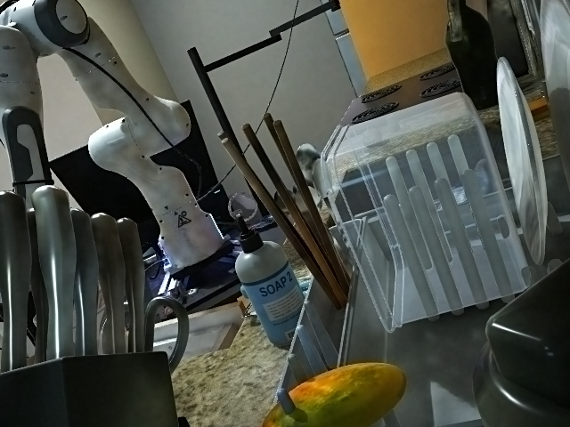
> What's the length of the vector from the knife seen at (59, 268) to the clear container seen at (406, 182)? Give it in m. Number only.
0.303
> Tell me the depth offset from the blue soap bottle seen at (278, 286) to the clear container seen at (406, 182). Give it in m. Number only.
-0.161
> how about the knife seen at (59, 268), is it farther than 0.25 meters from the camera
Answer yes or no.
yes
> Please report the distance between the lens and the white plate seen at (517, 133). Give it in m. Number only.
0.600
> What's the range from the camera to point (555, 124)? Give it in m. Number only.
0.570
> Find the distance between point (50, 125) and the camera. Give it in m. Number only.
2.636
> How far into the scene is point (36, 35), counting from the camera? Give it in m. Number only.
0.995
